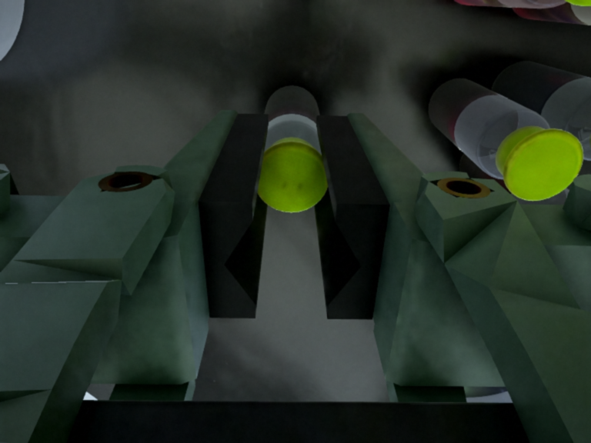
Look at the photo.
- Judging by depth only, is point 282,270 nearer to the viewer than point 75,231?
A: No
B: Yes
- A
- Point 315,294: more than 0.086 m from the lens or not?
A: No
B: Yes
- B
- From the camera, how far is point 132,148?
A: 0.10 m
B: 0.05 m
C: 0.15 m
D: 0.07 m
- C
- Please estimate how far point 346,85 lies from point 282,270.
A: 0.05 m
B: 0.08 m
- B
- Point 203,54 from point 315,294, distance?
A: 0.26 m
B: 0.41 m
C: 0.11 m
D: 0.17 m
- C
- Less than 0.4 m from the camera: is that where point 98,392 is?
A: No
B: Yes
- A
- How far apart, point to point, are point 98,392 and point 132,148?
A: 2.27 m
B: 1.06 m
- B
